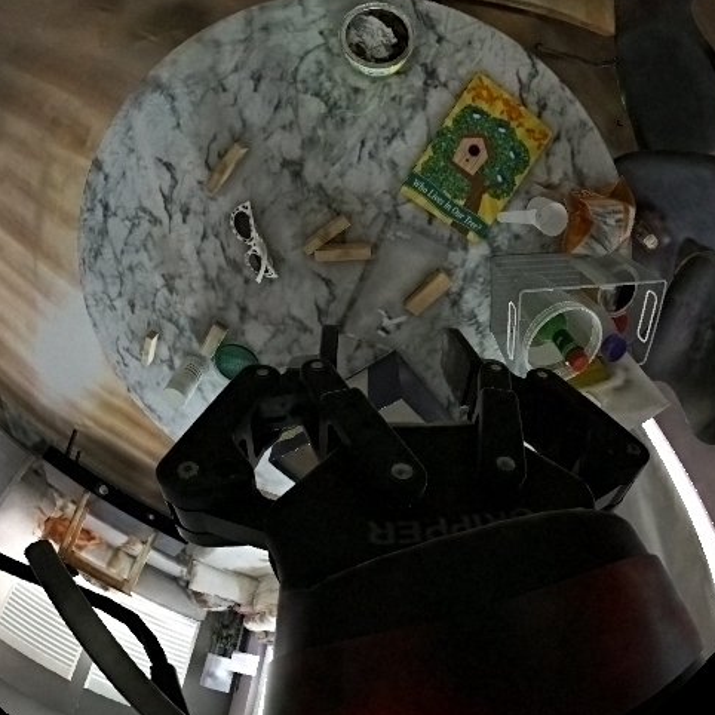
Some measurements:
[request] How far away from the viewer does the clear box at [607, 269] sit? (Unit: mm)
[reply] Its depth is about 392 mm.
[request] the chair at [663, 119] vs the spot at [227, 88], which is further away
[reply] the chair at [663, 119]
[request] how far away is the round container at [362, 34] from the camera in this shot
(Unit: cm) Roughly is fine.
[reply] Estimated at 27 cm.
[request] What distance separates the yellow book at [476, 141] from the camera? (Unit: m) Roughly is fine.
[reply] Estimated at 0.37 m.
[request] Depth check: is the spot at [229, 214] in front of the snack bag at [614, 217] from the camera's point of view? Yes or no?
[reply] No
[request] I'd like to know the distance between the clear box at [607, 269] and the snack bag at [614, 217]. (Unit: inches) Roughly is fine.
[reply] Around 3 in, point to point.
